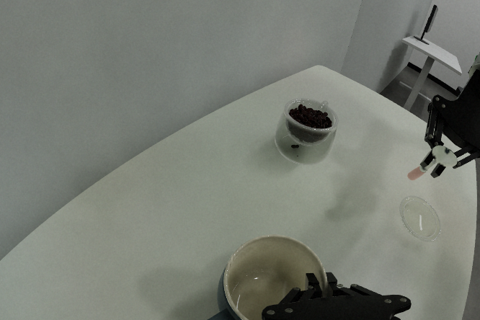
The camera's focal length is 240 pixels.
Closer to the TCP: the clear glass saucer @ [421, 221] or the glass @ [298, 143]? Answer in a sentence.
Between the glass @ [298, 143] and the clear glass saucer @ [421, 221], the end-of-arm tool is nearest to the glass.
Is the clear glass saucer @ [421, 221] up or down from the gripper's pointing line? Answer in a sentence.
For pointing at the clear glass saucer @ [421, 221], the required vertical shift in the end effector's frame is up.
